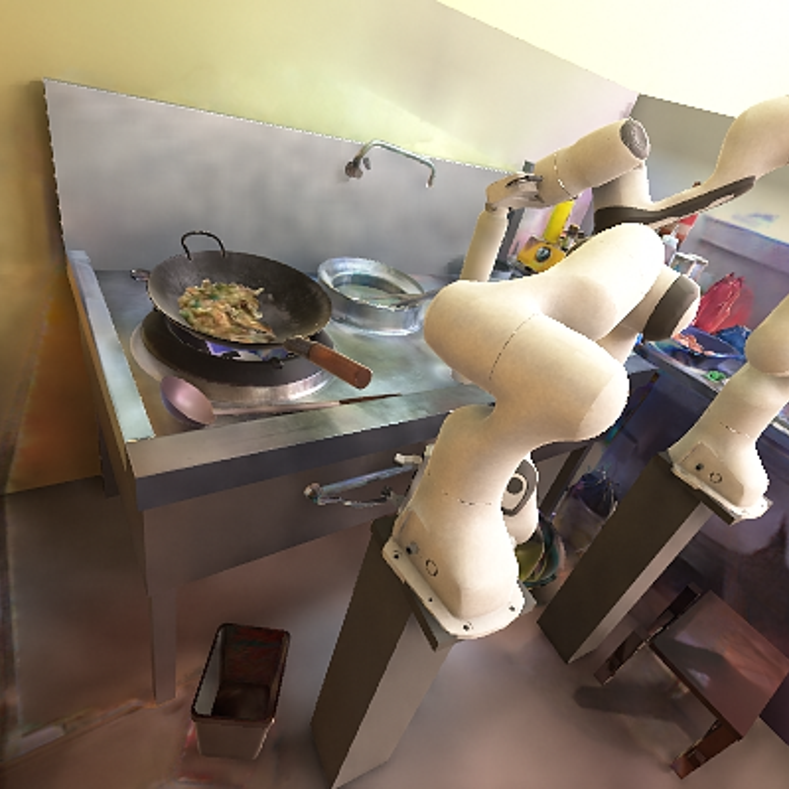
Who is nearer to the camera, the floor bin or the metal tap? Answer: the floor bin
Which of the ladle near 186,399 and the metal pot near 340,275 is the camera farther from? Answer: the metal pot
What is the true 3D distance from the ladle near 186,399 to the low wooden stool near 707,661? I need it in feet. Write numbers in words. Answer: five feet
